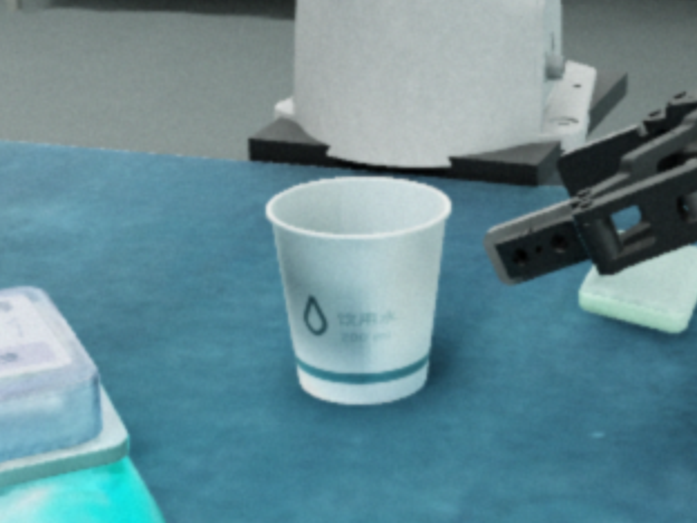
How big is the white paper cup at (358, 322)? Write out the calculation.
Actual span: about 9.9 cm
Endpoints: (358, 176), (358, 403)
Span in pixels = 403 - 176 = 227 px
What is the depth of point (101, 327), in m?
0.841
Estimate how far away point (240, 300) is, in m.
0.868
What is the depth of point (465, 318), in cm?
84.3
